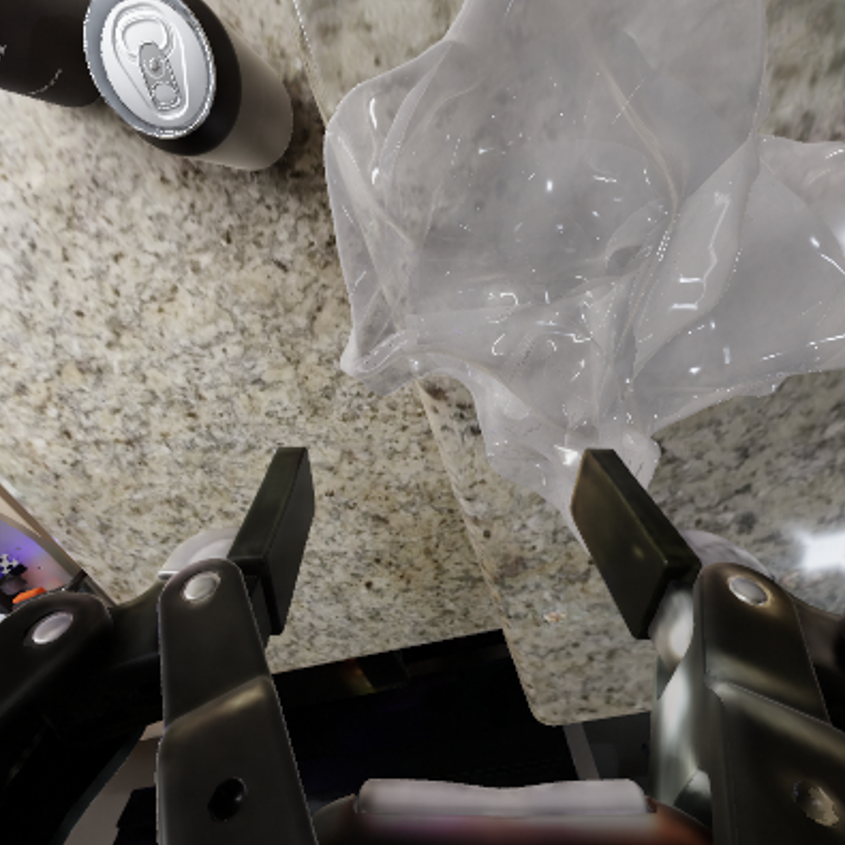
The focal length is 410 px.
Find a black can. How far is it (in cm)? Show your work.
Position in the image: (200, 80)
Endpoints: (132, 130), (232, 30)
Apparent size = √((232 - 132)² + (130 - 30)²) = 141 px
True size ≈ 6.5 cm
Distance from the camera = focal length × true size / apparent size = 410 × 6.5 / 141 = 18.9 cm
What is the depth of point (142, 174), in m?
0.303
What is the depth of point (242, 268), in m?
0.332
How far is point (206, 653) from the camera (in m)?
0.053
